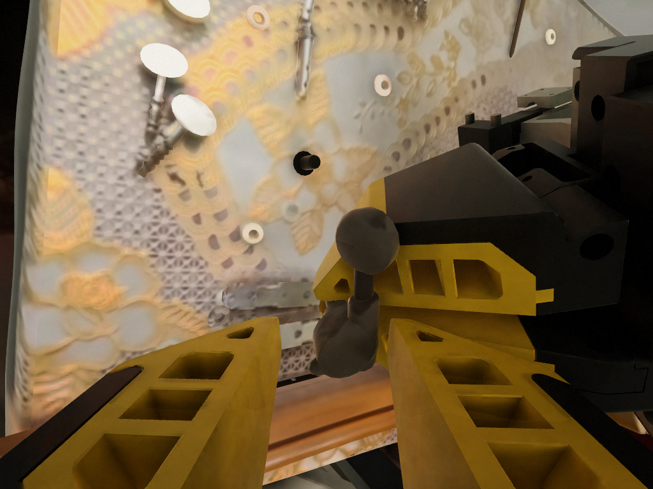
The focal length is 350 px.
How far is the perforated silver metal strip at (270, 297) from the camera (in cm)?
20.2
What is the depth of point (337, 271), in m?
0.099
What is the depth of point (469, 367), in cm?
7.2
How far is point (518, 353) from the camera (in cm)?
8.5
